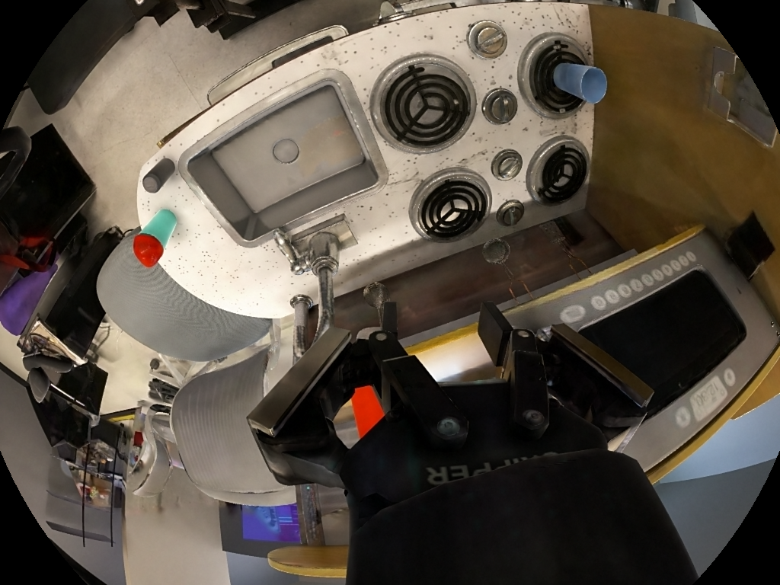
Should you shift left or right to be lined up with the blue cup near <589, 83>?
It's right for the blue cup near <589, 83>.

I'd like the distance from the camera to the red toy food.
Roughly 274 mm from the viewpoint.

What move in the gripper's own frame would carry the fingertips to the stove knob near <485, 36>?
The fingertips will meet the stove knob near <485, 36> after a gripper-frame move of 80 mm right, 258 mm up and 175 mm forward.

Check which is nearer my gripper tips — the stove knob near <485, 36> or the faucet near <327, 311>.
The faucet sits closer.

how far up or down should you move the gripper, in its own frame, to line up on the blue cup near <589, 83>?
The blue cup near <589, 83> is 227 mm up.

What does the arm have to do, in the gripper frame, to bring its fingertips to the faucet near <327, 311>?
Move the gripper 101 mm left, 71 mm down and 140 mm forward.

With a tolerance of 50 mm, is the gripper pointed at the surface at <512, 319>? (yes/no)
no

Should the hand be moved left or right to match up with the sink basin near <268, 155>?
Going by the photo, left.

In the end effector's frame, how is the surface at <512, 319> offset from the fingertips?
The hand-frame displacement from the fingertips to the surface at <512, 319> is 73 mm right, 33 mm down and 50 mm forward.

